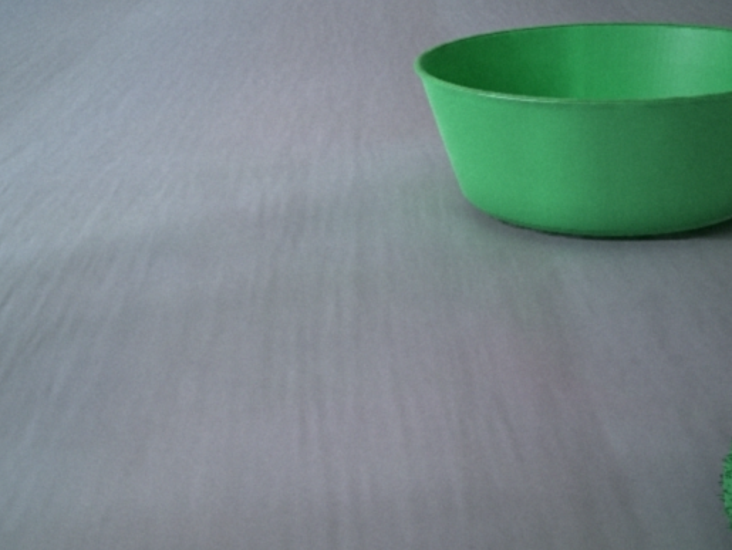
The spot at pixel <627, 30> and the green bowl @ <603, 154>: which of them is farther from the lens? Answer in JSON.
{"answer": "spot at pixel <627, 30>"}

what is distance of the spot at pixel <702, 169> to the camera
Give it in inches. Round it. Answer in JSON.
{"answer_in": 12}

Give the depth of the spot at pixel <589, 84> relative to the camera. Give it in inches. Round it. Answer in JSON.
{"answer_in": 16}

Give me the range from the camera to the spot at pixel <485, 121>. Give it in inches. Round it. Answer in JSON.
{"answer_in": 13}

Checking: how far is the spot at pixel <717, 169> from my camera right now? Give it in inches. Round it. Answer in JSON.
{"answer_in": 12}

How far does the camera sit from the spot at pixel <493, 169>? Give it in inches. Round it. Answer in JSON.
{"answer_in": 13}

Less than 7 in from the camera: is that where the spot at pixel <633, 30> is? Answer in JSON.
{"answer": false}

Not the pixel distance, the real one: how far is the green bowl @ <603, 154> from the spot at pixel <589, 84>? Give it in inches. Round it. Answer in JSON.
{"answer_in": 4}

